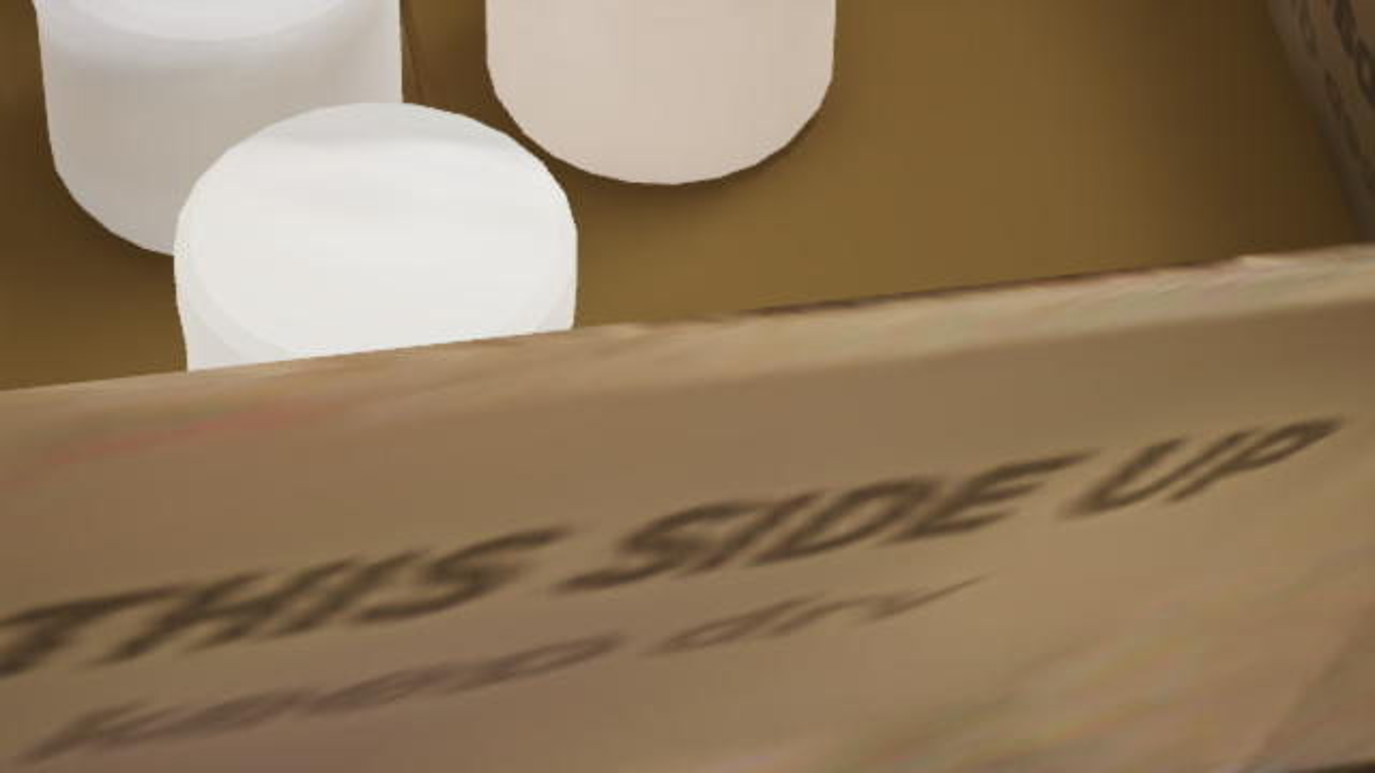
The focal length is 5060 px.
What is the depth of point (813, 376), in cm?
84.3
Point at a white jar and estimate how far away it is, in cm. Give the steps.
Pixel: (727, 123)
Endpoints: (494, 92), (827, 92)
Apparent size = 827 - 494 = 333 px
True size ~ 6.8 cm
Depth = focal length * true size / apparent size = 5060 * 6.8 / 333 = 103.3 cm
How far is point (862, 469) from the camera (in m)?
0.86
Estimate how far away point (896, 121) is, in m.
1.04
